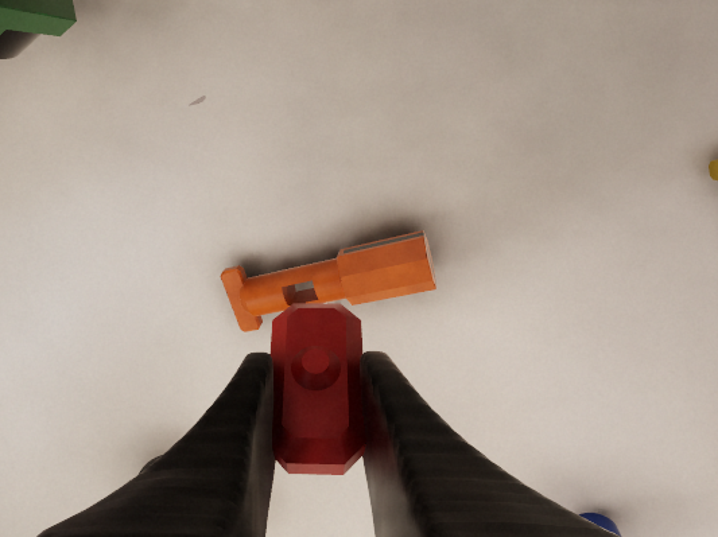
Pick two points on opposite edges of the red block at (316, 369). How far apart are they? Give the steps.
Physical span ≈ 3.9 cm
Edge pixels: (315, 302), (320, 474)
Span in pixels = √((320 − 315)² + (474 − 302)²) = 172 px
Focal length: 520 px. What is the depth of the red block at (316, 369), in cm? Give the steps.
Depth = focal length × physical span ÷ span in pixels = 520 × 3.9 ÷ 172 = 11.8 cm
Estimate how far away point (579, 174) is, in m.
0.170
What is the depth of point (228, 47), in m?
0.176
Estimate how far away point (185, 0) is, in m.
0.174
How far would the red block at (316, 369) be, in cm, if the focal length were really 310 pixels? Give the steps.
Depth = focal length × physical span ÷ span in pixels = 310 × 3.9 ÷ 172 = 7.0 cm
